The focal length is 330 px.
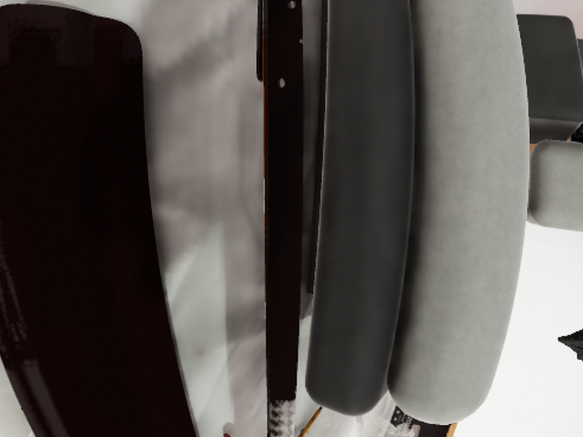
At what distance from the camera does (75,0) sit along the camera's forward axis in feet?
0.419

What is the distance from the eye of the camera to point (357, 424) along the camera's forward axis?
0.561 meters

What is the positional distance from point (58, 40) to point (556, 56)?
0.429 metres

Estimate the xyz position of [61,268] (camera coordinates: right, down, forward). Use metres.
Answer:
(-0.107, 0.023, 0.129)

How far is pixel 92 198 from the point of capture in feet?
0.486

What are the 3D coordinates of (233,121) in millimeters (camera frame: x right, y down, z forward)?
(-43, -73, 240)

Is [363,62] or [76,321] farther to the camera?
[363,62]

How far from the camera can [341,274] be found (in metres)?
0.230

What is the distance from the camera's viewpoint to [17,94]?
102 millimetres

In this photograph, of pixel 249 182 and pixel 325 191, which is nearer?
pixel 325 191

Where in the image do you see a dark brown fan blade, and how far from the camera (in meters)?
(32,63), 0.107 meters

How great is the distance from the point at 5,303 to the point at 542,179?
42.0cm

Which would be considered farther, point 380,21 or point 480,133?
point 380,21

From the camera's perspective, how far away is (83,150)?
142 mm

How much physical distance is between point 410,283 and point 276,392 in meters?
0.123

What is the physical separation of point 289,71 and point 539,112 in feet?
0.979

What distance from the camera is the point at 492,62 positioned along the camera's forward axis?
174mm

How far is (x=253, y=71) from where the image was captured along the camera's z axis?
0.828 feet
